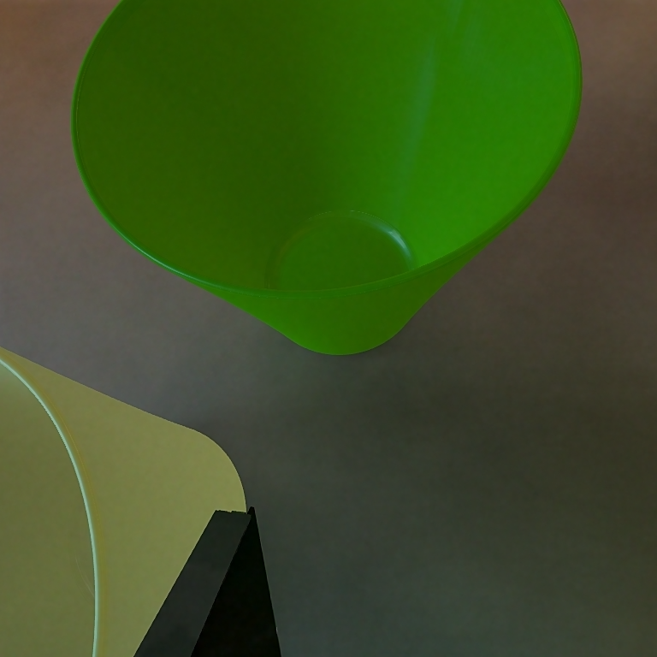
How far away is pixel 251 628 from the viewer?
0.142ft

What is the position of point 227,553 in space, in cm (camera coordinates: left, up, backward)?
(1.4, -3.2, -5.2)

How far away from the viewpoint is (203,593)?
4.6 centimetres

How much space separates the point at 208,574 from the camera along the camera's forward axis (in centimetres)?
4.9

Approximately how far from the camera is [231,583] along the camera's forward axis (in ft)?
0.158

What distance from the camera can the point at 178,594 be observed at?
4.6 centimetres

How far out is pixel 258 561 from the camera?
52mm

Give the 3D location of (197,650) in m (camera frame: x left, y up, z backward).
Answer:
(0.015, -0.036, -0.041)

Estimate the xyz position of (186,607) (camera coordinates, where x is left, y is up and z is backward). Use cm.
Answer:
(1.7, -3.4, -4.5)

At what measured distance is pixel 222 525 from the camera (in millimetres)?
57

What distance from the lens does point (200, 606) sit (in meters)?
0.045

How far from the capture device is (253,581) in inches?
1.92
